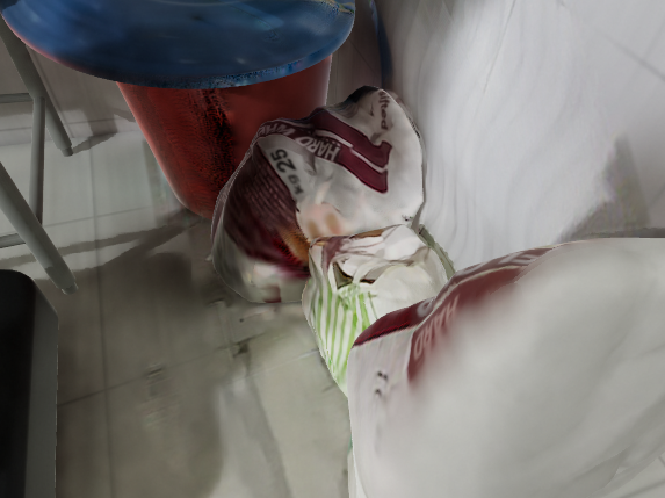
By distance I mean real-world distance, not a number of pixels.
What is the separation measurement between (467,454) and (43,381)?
2.698ft

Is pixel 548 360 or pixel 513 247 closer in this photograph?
pixel 548 360

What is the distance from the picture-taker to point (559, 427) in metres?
0.337

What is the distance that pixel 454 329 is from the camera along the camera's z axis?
363mm

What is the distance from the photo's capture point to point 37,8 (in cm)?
72.7

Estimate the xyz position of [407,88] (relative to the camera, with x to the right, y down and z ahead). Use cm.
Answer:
(18.3, -36.6, 93.2)

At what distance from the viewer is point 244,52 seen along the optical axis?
27.73 inches

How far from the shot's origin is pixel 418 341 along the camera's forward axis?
1.450 feet

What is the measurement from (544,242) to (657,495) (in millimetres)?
383

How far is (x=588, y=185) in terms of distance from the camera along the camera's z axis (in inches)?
20.38

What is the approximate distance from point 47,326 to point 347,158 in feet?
2.159

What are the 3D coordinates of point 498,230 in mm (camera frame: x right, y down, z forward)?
(315, -35, 746)

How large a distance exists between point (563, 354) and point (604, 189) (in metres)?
0.314

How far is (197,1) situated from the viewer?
72.7 centimetres

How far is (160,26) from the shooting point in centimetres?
69.2
